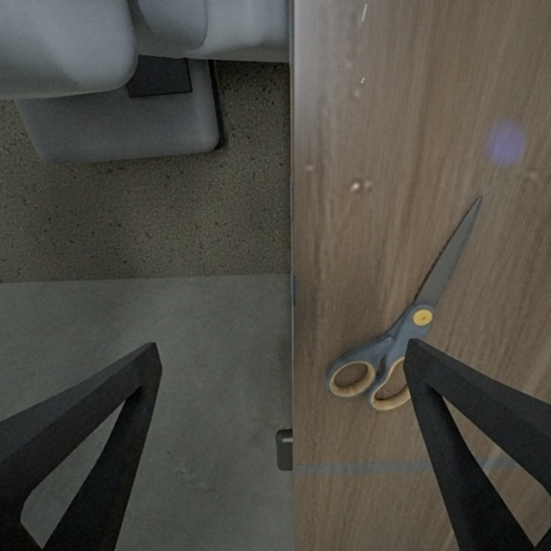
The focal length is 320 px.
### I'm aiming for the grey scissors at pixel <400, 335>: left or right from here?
right

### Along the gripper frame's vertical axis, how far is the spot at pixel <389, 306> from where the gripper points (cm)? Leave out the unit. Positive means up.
-6.1

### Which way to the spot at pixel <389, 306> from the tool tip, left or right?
right

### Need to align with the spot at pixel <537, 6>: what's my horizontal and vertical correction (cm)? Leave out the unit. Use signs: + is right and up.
[+12.8, +12.1]

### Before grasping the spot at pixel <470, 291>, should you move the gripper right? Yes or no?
Yes.

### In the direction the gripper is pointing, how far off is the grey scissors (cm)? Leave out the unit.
10.9

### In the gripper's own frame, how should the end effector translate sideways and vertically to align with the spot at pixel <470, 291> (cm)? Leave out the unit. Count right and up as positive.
[+14.5, -4.7]

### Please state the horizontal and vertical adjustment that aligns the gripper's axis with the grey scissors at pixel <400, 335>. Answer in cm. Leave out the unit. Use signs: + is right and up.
[+9.5, -8.1]

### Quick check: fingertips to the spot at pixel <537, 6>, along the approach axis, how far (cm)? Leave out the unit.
11.7

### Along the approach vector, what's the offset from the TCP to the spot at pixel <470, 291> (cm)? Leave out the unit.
12.0

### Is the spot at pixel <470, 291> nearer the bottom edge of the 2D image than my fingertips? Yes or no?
No.

